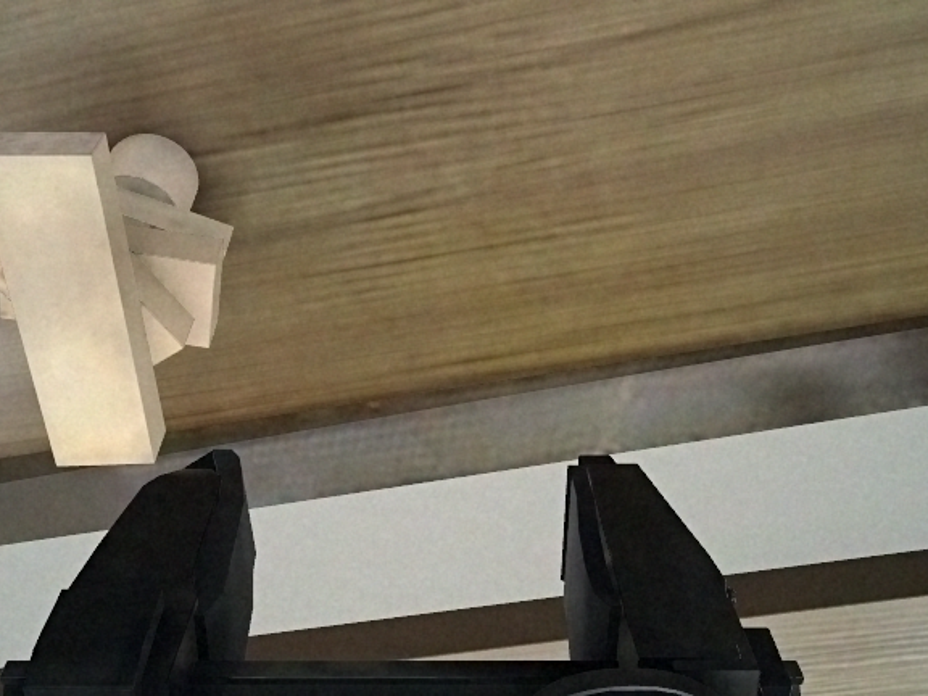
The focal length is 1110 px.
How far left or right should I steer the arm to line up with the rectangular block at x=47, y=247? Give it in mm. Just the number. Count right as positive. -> -90
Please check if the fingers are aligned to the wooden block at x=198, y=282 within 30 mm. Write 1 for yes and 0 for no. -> 0
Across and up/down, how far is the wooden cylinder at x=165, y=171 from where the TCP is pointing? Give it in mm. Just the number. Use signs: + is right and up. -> -75, 2
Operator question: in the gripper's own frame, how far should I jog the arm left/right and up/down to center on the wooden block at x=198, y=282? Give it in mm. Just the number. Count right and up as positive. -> -60, -19
